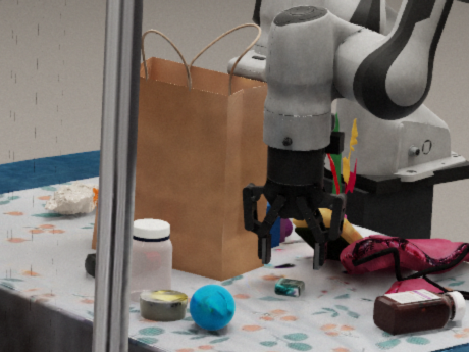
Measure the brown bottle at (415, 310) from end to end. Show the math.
True size ≈ 10.8 cm
Endpoints: (373, 317), (454, 305)
Size in the image = sqrt((454 - 373)^2 + (317 - 305)^2) = 82 px
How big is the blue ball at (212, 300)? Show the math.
True size ≈ 5.9 cm
Endpoints: (212, 283), (212, 330)
Size in the image = 330 - 283 = 47 px
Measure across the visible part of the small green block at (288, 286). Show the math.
True size ≈ 3.9 cm
Endpoints: (275, 285), (304, 289)
Size in the image = sqrt((304 - 275)^2 + (289 - 285)^2) = 29 px
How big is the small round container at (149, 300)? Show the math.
True size ≈ 6.1 cm
Endpoints: (139, 305), (187, 305)
Size in the image = 187 - 139 = 48 px
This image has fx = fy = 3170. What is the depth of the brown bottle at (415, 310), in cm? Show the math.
Depth = focal length * true size / size in the image = 3170 * 10.8 / 82 = 417.5 cm
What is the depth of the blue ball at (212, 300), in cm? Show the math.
Depth = focal length * true size / size in the image = 3170 * 5.9 / 47 = 397.9 cm
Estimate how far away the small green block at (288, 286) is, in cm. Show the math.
Depth = focal length * true size / size in the image = 3170 * 3.9 / 29 = 426.3 cm
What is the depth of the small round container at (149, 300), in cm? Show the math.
Depth = focal length * true size / size in the image = 3170 * 6.1 / 48 = 402.9 cm
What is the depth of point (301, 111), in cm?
410.3
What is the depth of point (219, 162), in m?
4.212
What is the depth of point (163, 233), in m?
4.128
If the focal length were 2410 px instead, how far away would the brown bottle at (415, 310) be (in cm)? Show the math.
Depth = focal length * true size / size in the image = 2410 * 10.8 / 82 = 317.4 cm
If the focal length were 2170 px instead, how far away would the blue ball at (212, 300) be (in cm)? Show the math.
Depth = focal length * true size / size in the image = 2170 * 5.9 / 47 = 272.4 cm
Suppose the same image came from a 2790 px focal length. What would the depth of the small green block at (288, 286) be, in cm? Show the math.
Depth = focal length * true size / size in the image = 2790 * 3.9 / 29 = 375.2 cm
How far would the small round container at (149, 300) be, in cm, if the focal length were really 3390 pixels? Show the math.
Depth = focal length * true size / size in the image = 3390 * 6.1 / 48 = 430.8 cm
